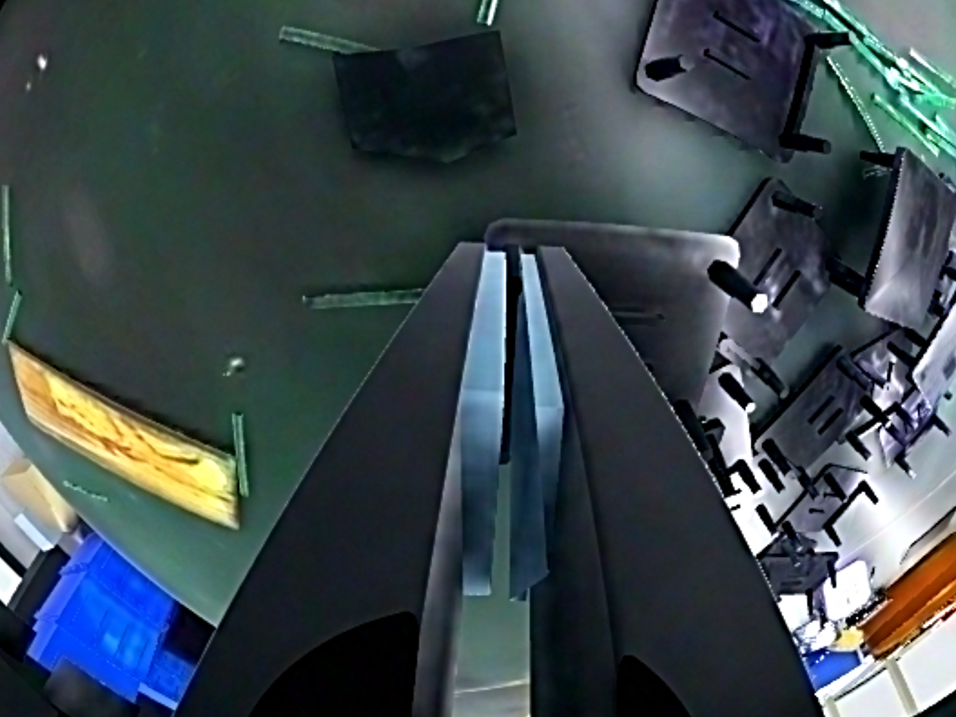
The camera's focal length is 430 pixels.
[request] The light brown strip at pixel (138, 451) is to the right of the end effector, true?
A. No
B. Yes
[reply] A. No
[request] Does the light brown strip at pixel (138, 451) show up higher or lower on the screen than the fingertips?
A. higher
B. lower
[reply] B. lower
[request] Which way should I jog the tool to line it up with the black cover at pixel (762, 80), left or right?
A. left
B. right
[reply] B. right
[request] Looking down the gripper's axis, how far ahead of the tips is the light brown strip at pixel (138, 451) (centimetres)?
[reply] 1.6 cm
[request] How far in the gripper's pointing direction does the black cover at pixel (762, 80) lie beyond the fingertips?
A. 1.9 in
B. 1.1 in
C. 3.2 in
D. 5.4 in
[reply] B. 1.1 in
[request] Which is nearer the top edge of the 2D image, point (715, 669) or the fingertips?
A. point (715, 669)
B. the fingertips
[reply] B. the fingertips
